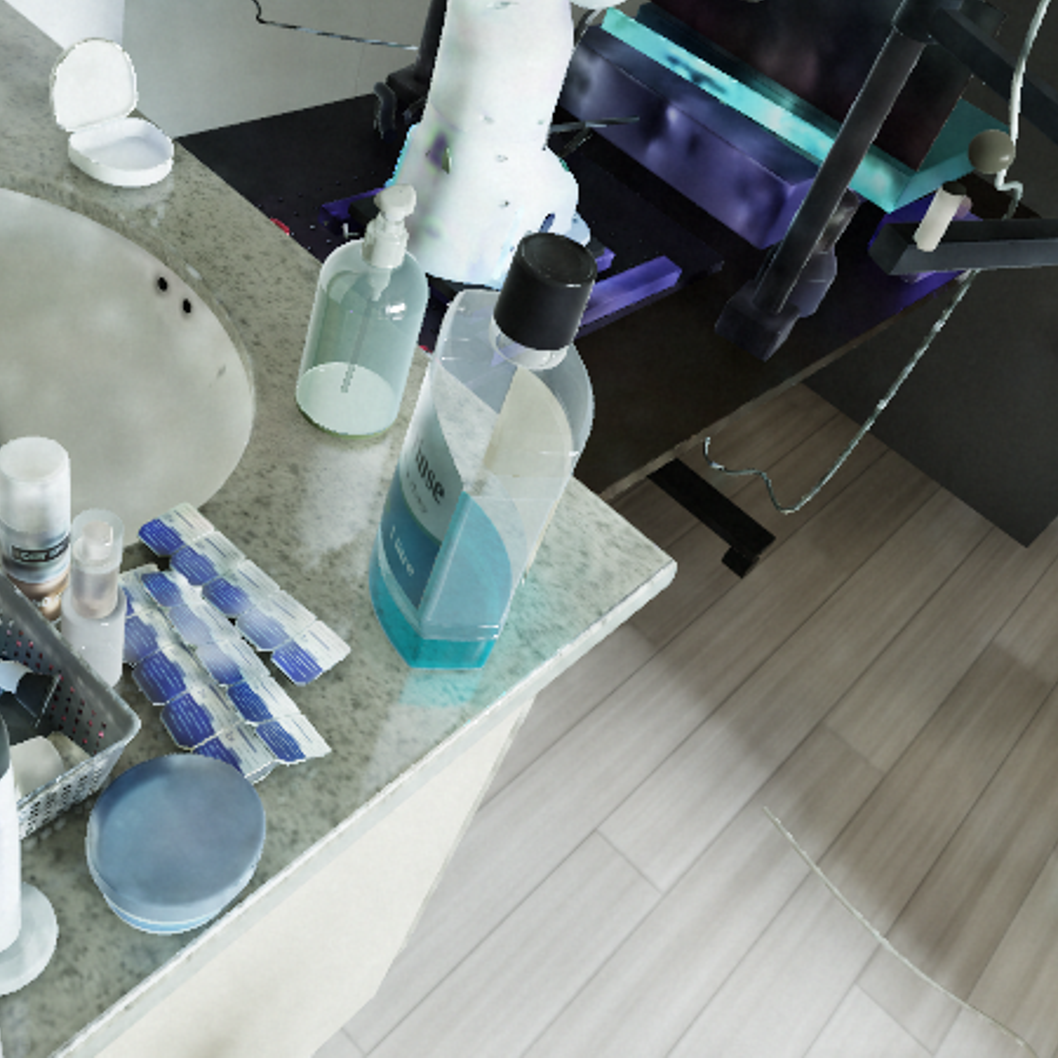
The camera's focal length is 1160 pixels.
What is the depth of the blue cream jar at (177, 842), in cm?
55.5
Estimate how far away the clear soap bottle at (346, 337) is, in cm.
75.2
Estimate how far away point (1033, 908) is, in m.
1.697
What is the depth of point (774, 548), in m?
2.079
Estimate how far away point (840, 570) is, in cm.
208.6
